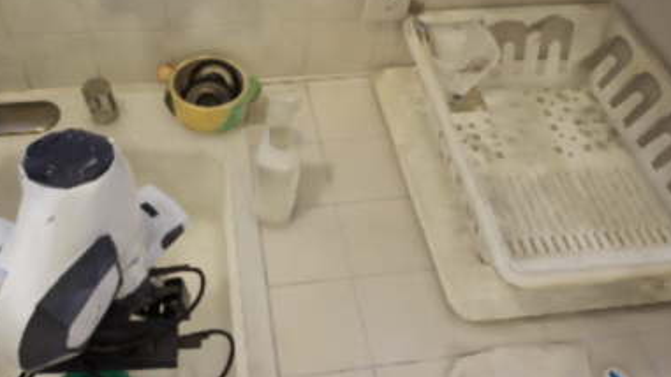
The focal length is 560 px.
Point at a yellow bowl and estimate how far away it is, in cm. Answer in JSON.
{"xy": [173, 74], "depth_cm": 84.5}
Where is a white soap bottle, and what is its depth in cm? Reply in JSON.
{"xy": [275, 192], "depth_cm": 70.3}
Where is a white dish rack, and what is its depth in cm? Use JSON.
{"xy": [562, 187], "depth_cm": 79.1}
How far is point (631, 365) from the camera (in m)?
0.67
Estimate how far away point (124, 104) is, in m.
0.89
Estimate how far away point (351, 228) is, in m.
0.77
